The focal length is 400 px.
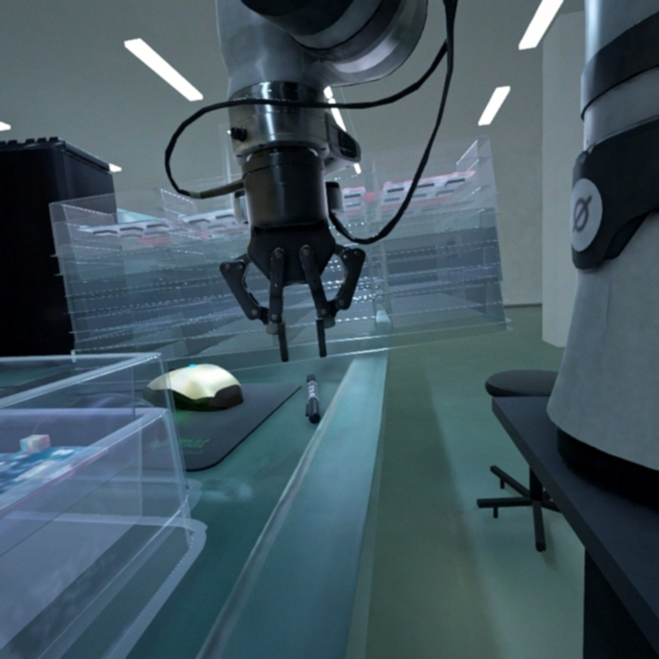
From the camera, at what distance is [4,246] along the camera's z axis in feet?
2.11

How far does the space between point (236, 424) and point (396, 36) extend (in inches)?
12.95

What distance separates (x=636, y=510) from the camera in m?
0.17

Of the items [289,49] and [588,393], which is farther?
[289,49]

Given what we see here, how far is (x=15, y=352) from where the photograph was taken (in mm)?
664

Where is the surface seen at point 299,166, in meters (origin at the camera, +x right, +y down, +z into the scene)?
(-0.026, -0.138, 0.339)

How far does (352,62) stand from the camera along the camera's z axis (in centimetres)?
31.3

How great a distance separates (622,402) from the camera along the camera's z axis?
0.17m

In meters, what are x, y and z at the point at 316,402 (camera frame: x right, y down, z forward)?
(-0.012, 0.064, 0.352)

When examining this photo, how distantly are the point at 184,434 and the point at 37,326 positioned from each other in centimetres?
50.9

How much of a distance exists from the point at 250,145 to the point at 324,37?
98mm

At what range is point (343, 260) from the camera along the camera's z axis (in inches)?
14.67

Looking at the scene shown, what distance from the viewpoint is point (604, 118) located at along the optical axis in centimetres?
18.2

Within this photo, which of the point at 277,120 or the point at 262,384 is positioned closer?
the point at 277,120

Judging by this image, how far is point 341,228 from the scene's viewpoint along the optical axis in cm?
37.9

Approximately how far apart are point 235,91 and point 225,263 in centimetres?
14.4

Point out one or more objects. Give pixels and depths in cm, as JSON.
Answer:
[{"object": "cream computer mouse", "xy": [194, 383], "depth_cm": 37.7}]

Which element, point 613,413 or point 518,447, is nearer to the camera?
point 613,413
